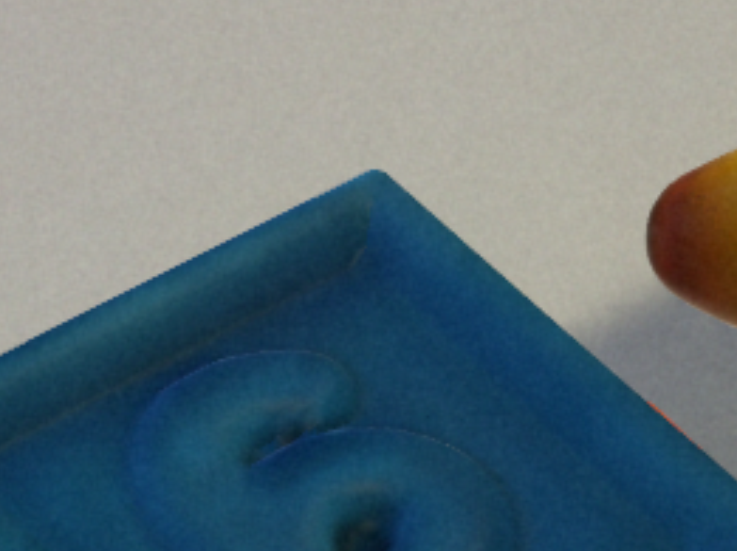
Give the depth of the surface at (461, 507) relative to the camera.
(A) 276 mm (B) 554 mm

A

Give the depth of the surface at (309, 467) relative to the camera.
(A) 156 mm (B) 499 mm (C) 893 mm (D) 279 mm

D

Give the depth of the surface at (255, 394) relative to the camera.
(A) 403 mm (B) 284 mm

B

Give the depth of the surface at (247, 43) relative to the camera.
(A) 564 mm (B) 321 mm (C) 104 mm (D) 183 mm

A

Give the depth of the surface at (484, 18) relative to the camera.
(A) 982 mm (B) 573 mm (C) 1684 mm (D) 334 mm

B

